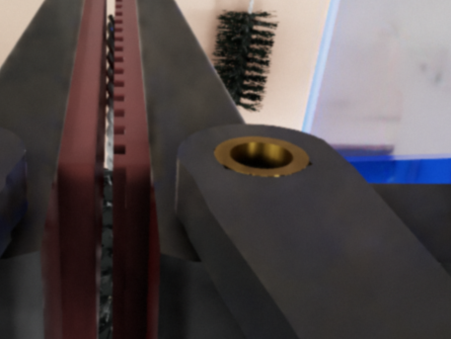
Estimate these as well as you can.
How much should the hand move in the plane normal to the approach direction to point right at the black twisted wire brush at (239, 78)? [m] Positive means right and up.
0.054, -0.071

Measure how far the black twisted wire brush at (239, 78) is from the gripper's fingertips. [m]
0.210

